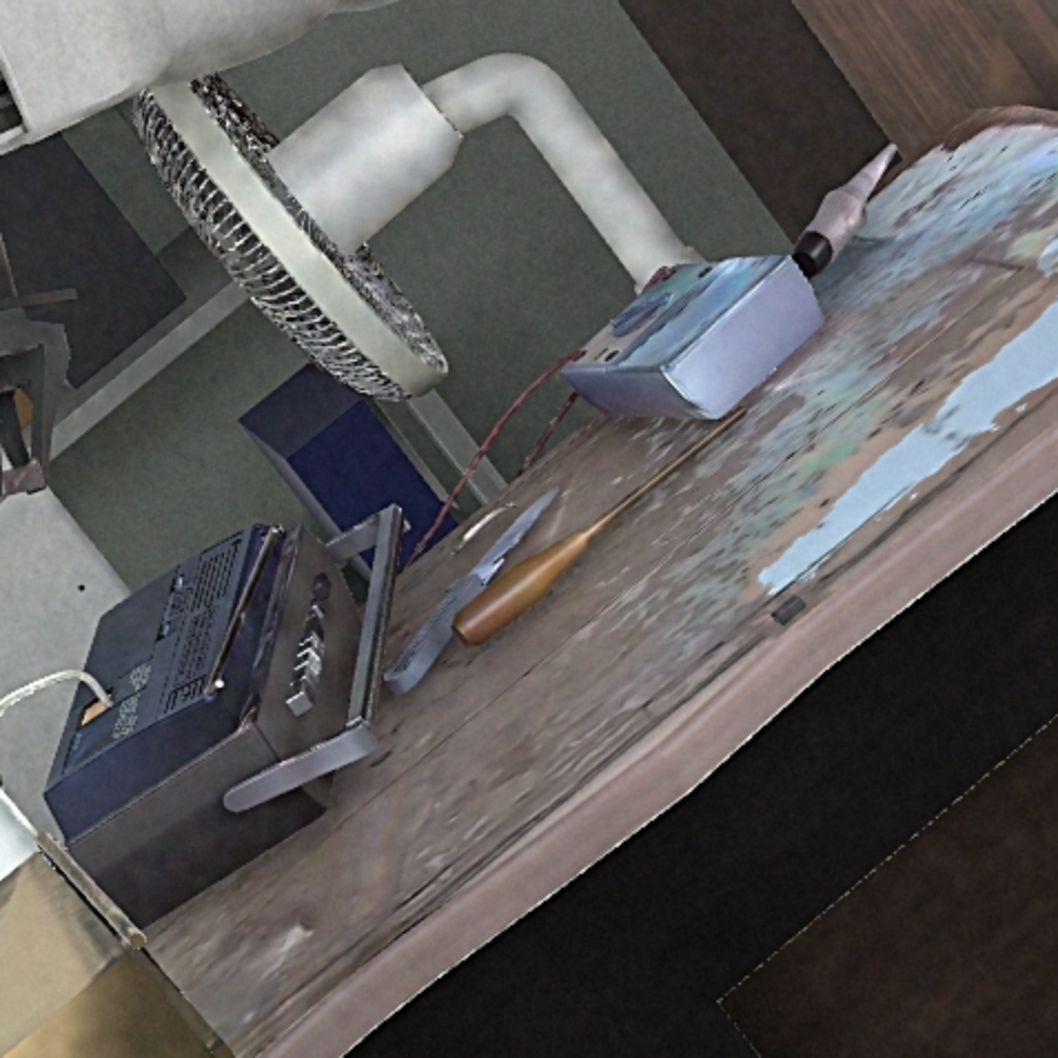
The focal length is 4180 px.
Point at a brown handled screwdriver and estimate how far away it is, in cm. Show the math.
Pixel: (522, 588)
Edges: (459, 639), (738, 406)
Apparent size = sqrt((738 - 459)^2 + (639 - 406)^2) = 363 px
Actual size ≈ 19.3 cm
Depth = focal length * actual size / apparent size = 4180 * 19.3 / 363 = 222.2 cm
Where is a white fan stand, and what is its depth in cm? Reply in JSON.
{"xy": [582, 174], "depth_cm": 274.8}
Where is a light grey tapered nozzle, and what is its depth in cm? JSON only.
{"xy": [823, 231], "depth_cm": 223.6}
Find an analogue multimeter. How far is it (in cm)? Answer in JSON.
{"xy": [744, 307], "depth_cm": 215.3}
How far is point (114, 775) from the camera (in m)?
2.052
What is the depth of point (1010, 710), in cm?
192.2
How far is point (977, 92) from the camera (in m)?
2.455
